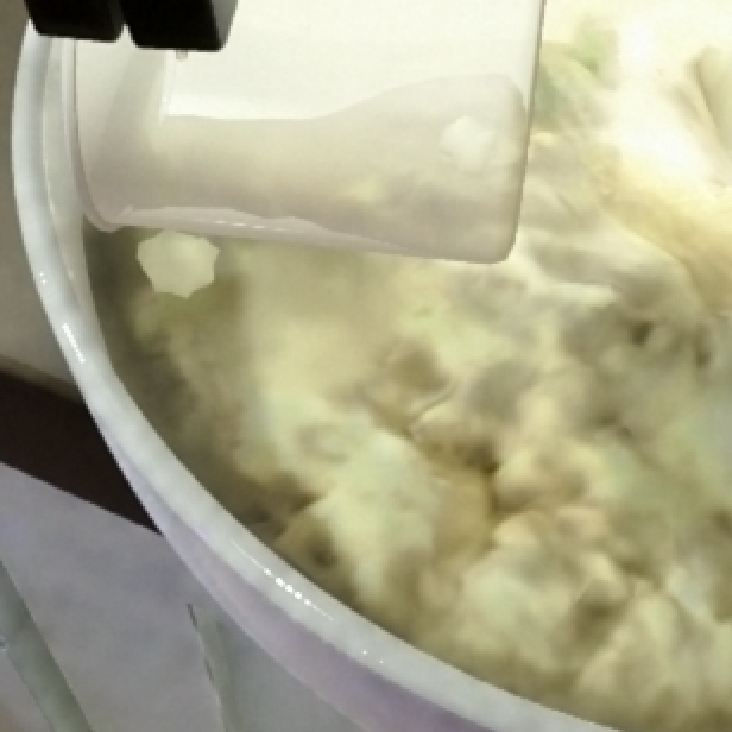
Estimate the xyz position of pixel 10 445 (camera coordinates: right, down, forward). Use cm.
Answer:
(-6.1, 1.4, 24.8)

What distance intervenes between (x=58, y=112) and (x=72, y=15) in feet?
0.174

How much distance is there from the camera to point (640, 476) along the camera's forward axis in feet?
0.498

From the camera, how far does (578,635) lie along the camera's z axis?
14.8 centimetres

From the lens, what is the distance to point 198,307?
16.9 centimetres

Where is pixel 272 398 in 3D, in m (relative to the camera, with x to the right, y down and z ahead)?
(-0.011, 0.003, 0.162)

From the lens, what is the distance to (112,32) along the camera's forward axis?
0.381 ft

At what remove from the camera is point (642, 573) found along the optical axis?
0.150 meters

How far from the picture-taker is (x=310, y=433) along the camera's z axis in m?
0.159

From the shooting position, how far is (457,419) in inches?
6.18

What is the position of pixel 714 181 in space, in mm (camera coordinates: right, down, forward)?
(40, -22, 170)

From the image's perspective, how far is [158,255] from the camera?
0.168 metres

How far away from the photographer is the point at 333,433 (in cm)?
15.9
